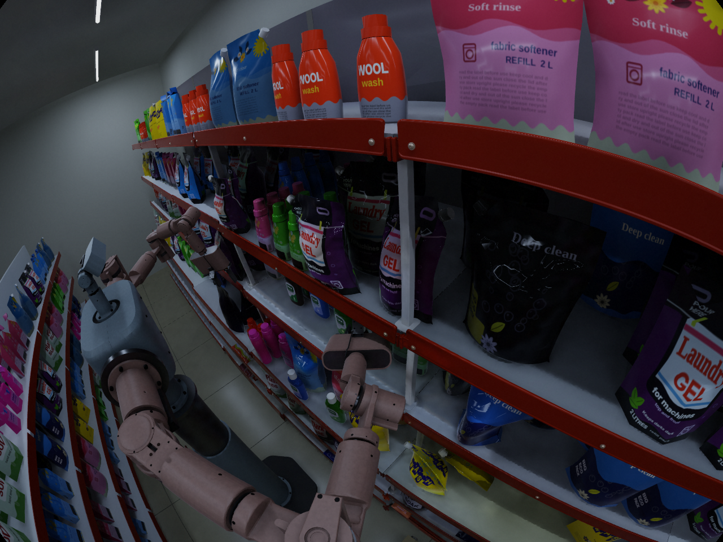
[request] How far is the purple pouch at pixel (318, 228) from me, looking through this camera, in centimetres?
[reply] 62.4 centimeters.
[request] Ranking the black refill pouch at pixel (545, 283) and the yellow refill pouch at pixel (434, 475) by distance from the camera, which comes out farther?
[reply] The yellow refill pouch.
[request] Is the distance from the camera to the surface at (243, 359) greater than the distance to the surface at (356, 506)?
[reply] Yes.
